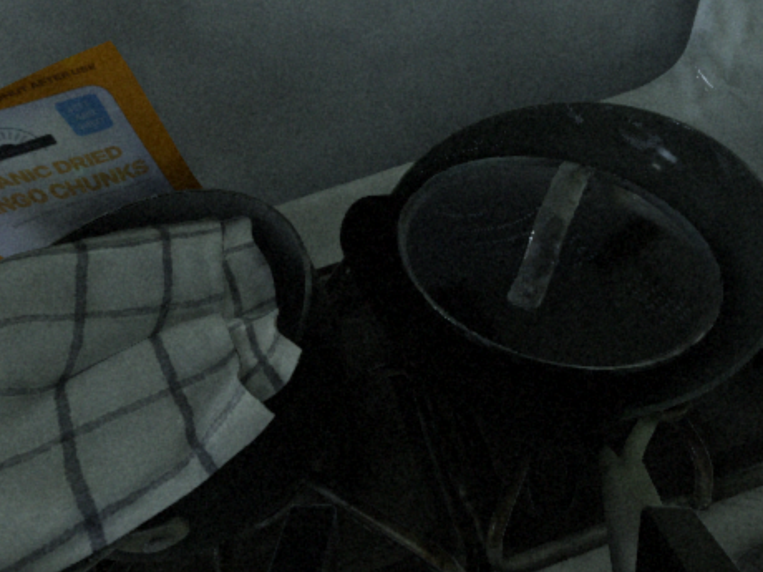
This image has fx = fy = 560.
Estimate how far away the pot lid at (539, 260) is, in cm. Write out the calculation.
Real span ~ 16.6 cm
Opposite edges: (396, 225), (721, 306)
Span in the image = sqrt((721 - 396)**2 + (306 - 225)**2) = 335 px
Depth = focal length * real span / span in the image = 560 * 16.6 / 335 = 27.7 cm
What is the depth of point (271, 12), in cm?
36.8
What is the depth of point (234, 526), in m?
0.235
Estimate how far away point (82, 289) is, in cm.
26.6
